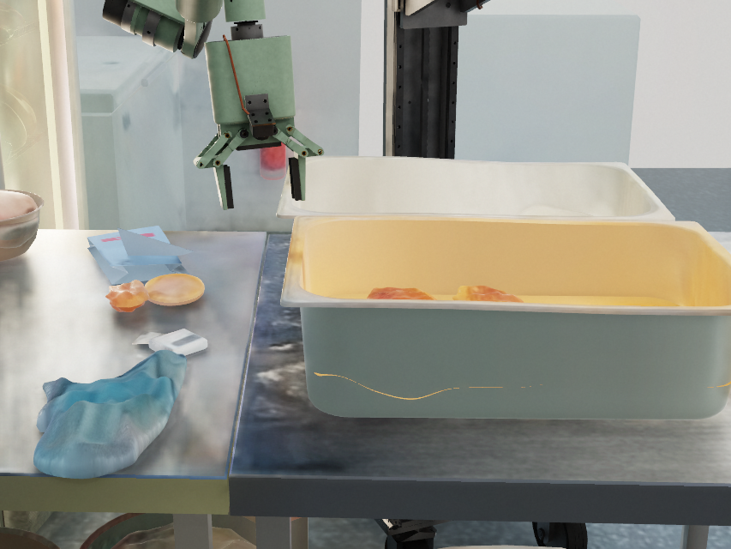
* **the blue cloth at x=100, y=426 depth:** 1.17 m
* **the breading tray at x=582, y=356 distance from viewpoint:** 1.24 m
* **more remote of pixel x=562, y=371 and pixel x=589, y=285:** pixel x=589, y=285
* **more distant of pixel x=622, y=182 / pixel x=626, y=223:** pixel x=622, y=182
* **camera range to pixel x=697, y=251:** 1.45 m
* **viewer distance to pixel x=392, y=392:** 1.26 m
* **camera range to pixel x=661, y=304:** 1.49 m
